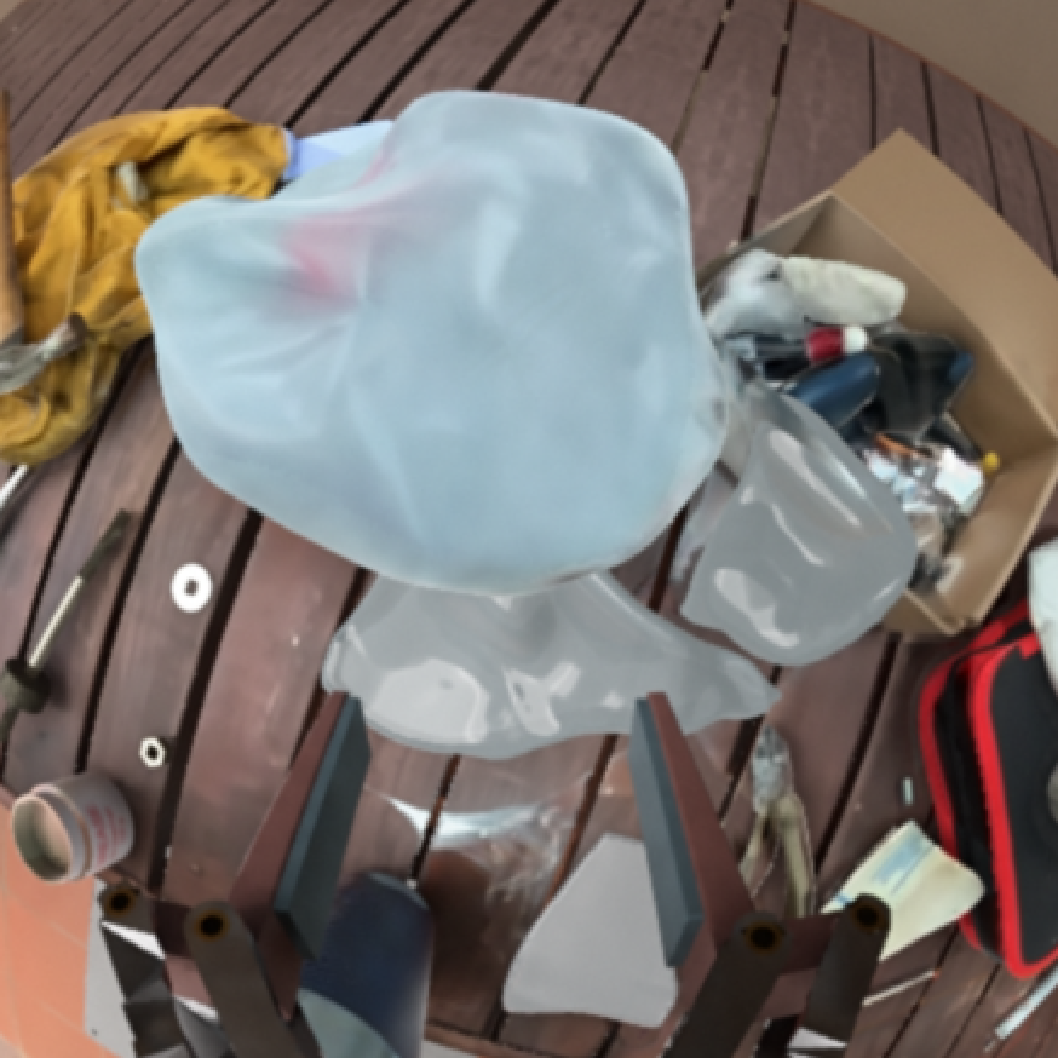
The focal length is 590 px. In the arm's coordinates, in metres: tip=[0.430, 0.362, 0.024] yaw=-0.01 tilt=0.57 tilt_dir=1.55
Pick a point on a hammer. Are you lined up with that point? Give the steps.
Hammer: at (1, 226)
Spot straight below the gripper: (508, 678)
Error right in the picture ~ -0.320 m
Error up in the picture ~ 0.261 m
Picture right, in the arm's axes = (cos(yaw), sin(yaw)) = (cos(-0.01), sin(-0.01)) = (1.000, -0.010)
Picture up, in the arm's axes = (-sin(yaw), cos(yaw)) = (0.010, 1.000)
Move = error right * picture right + error up * picture up = -0.320 * (1.000, -0.010) + 0.261 * (0.010, 1.000) = (-0.317, 0.264) m
New position = tip + move = (0.430, 0.362) + (-0.317, 0.264) = (0.113, 0.626) m
Length of the move = sqrt((-0.317)**2 + 0.264**2) = 0.413 m
Lined up (within 0.02 m)? 0.413 >= 0.02, so no
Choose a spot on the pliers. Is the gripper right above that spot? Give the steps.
Pliers: at (768, 756)
Spot straight below the gripper: (508, 678)
Error right in the picture ~ 0.126 m
Error up in the picture ~ -0.043 m
Picture right, in the arm's axes = (cos(yaw), sin(yaw)) = (cos(-0.01), sin(-0.01)) = (1.000, -0.010)
Picture up, in the arm's axes = (-sin(yaw), cos(yaw)) = (0.010, 1.000)
Move = error right * picture right + error up * picture up = 0.126 * (1.000, -0.010) + (-0.043) * (0.010, 1.000) = (0.126, -0.044) m
New position = tip + move = (0.430, 0.362) + (0.126, -0.044) = (0.556, 0.318) m
Length of the move = sqrt(0.126**2 + (-0.044)**2) = 0.133 m
Lined up (within 0.02 m)? 0.133 >= 0.02, so no
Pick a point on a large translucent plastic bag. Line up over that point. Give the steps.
Large translucent plastic bag: at (485, 303)
Spot straight below the gripper: (508, 678)
Error right in the picture ~ -0.003 m
Error up in the picture ~ 0.100 m
Picture right, in the arm's axes = (cos(yaw), sin(yaw)) = (cos(-0.01), sin(-0.01)) = (1.000, -0.010)
Picture up, in the arm's axes = (-sin(yaw), cos(yaw)) = (0.010, 1.000)
Move = error right * picture right + error up * picture up = -0.003 * (1.000, -0.010) + 0.100 * (0.010, 1.000) = (-0.002, 0.100) m
New position = tip + move = (0.430, 0.362) + (-0.002, 0.100) = (0.428, 0.462) m
Length of the move = sqrt((-0.002)**2 + 0.100**2) = 0.100 m
Lined up to begin with (within 0.02 m)? 0.100 >= 0.02, so no
